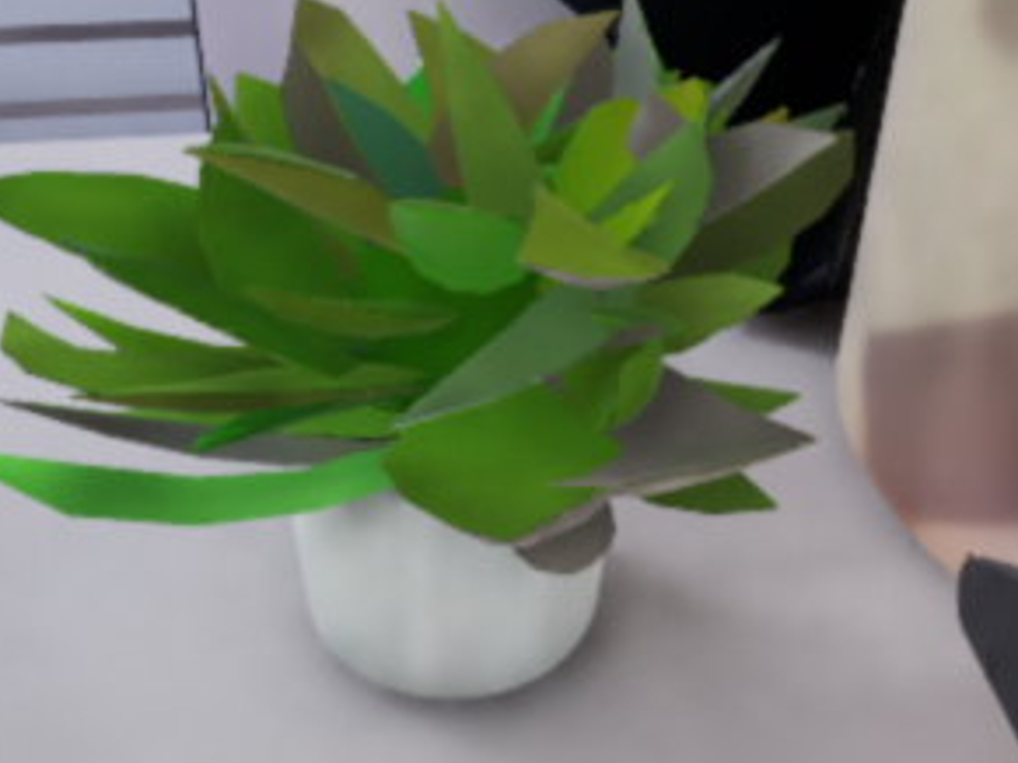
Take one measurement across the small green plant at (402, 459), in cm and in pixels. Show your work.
Physical size ~ 9.5 cm
Opposite edges: (390, 67), (410, 692)
Apparent size = sqrt((410 - 390)**2 + (692 - 67)**2) = 625 px
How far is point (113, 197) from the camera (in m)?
0.19
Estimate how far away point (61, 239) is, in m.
0.18
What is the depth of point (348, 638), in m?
0.21
